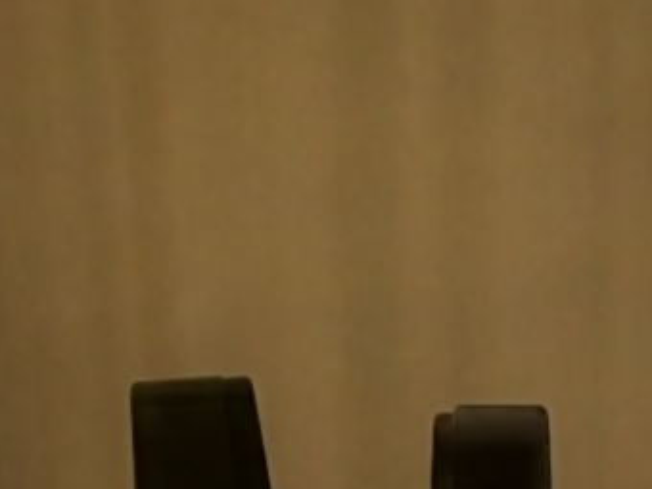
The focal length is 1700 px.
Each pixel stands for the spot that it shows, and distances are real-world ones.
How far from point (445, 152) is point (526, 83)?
11 millimetres

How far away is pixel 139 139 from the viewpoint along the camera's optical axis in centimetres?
17.3

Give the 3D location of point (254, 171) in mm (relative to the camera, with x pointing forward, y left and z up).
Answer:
(174, 7, 7)

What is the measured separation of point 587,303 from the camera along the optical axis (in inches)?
7.05

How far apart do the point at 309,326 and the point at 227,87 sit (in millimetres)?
27

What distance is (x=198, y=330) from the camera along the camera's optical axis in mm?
179

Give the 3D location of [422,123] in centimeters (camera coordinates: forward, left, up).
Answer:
(17.3, -1.0, 1.2)

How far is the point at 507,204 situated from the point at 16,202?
5.0cm

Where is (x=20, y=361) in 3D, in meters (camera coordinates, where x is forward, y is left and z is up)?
(0.180, 0.032, -0.012)

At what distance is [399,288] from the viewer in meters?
0.18

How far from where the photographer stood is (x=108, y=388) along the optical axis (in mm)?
181

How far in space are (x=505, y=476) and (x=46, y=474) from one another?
0.333 ft

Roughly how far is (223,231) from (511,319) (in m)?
0.03

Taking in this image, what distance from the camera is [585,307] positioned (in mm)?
179

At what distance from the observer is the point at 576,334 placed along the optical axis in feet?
0.59

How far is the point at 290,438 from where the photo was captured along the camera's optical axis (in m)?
0.18

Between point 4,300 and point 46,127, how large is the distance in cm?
1.9

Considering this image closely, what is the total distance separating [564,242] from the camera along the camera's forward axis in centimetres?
17.7
